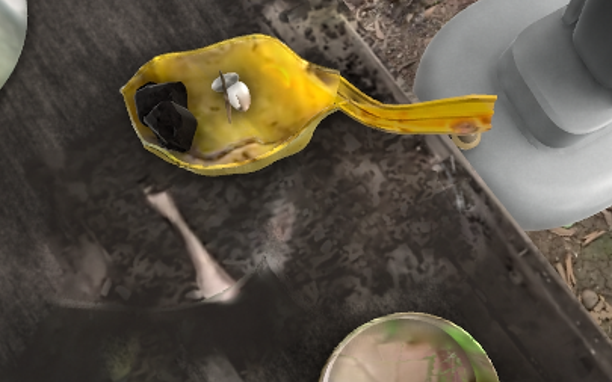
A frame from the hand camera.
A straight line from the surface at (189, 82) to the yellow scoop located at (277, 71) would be 2.5 inches long.
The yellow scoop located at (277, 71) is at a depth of 9.4 inches.
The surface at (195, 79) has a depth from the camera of 9.8 inches.
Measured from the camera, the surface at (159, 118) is 9.0 inches away.
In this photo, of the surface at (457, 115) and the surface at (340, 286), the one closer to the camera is the surface at (457, 115).
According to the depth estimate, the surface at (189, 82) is 9.9 inches from the camera.
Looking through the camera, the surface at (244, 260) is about 8.8 inches away.
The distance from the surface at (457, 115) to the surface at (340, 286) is 5.2 inches.
